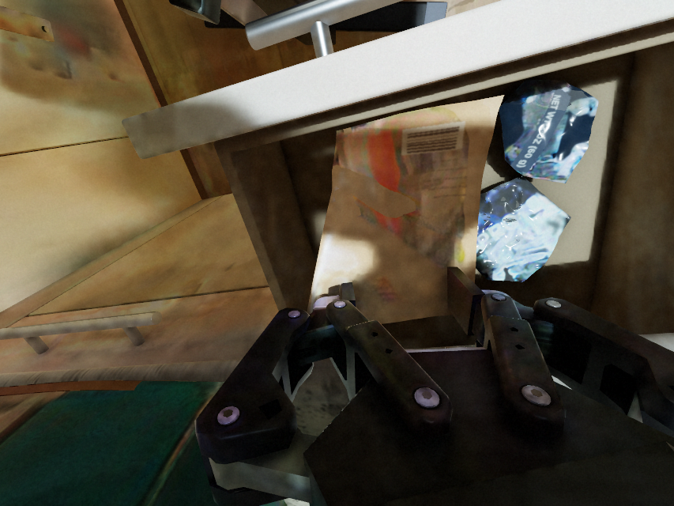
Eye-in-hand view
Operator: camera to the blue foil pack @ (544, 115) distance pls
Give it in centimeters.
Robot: 16.9
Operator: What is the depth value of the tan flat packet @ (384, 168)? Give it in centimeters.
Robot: 14.3
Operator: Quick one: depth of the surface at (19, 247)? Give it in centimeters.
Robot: 47.7
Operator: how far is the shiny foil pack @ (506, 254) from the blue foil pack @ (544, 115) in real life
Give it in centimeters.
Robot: 8.8
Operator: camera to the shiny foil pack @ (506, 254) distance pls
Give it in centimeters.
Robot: 20.6
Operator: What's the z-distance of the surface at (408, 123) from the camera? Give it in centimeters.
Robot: 14.2
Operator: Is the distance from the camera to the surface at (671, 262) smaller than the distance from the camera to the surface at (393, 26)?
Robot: yes
